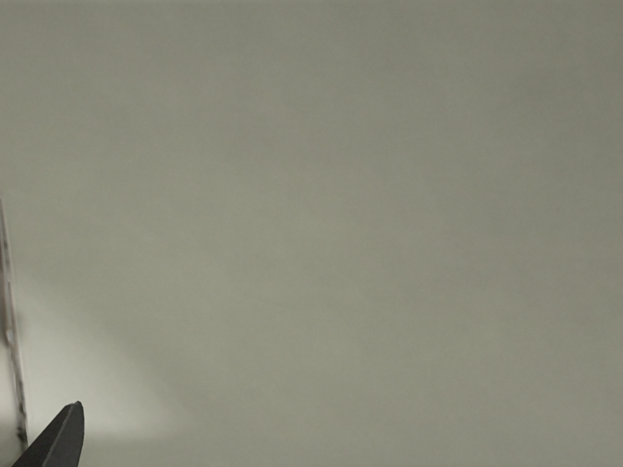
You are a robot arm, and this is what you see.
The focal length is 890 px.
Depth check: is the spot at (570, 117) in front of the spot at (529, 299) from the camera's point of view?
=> Yes
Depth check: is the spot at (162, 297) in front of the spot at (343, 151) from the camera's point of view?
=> No
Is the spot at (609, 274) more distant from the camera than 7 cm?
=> Yes
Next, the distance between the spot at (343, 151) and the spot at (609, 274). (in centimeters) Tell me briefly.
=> 5.9 cm
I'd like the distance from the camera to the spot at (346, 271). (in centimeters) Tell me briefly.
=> Approximately 18.7 cm.
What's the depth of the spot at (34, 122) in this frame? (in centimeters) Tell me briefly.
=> The spot at (34, 122) sits about 17.6 cm away.
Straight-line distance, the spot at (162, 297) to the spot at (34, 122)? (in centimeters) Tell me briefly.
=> It comes to 4.8 cm.
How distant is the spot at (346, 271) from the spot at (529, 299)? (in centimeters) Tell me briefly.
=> Estimated: 3.8 cm.
